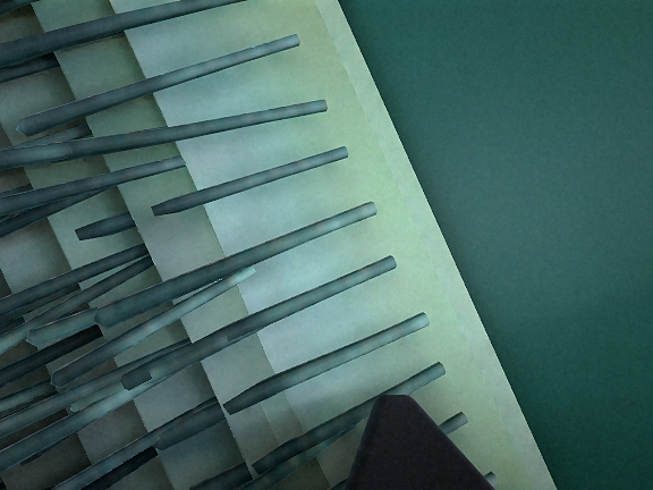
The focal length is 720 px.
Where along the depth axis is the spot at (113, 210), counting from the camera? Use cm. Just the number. 9.4
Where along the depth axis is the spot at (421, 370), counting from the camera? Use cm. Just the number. 10.1
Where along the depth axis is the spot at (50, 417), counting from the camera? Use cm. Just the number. 9.3
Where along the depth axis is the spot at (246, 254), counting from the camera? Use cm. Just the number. 9.5
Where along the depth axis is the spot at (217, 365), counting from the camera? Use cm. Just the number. 9.4
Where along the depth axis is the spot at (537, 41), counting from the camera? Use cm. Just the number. 10.6
